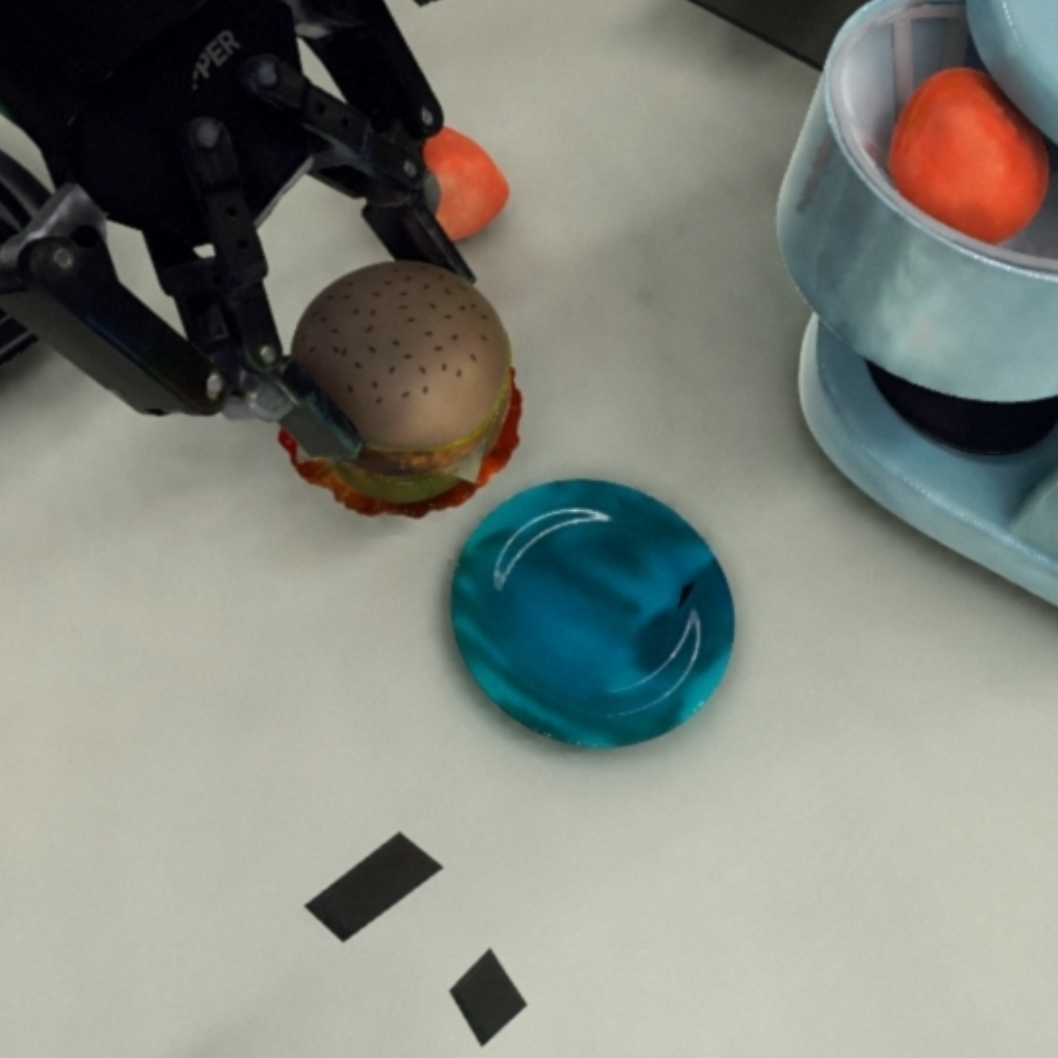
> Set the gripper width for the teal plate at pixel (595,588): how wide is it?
My estimate is 10.5 centimeters.
